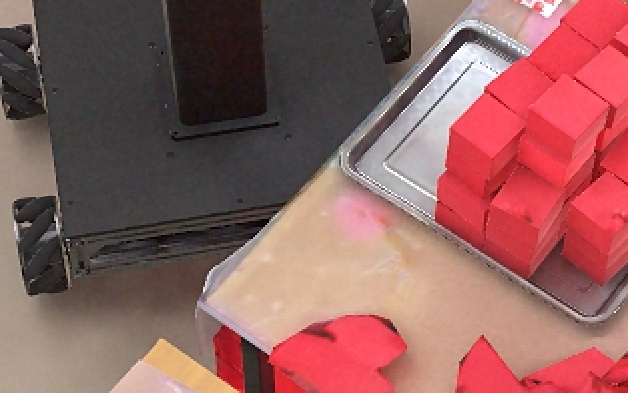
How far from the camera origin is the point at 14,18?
11.325 ft

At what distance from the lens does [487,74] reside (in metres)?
2.451

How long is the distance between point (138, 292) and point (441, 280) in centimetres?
96.7

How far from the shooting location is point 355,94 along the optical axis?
3.020 meters

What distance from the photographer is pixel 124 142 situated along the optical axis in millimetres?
2973

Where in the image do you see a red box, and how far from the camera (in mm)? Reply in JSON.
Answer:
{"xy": [557, 168], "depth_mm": 2169}

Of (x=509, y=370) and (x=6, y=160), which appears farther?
(x=6, y=160)

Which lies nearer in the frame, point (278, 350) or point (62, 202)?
point (278, 350)

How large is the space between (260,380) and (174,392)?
0.214m

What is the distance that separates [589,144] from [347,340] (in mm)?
365

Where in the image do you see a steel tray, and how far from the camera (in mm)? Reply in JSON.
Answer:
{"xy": [471, 60], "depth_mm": 2465}

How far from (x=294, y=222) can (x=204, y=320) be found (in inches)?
6.80

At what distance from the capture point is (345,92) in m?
3.022

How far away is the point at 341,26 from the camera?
3093 mm

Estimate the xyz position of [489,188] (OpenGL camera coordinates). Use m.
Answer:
(0.208, 0.009, -2.223)

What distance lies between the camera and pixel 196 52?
2.818 m

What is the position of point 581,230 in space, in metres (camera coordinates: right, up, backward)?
(0.315, -0.040, -2.206)

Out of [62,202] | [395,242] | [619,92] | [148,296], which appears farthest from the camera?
[148,296]

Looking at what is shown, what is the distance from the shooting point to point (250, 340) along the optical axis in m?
2.261
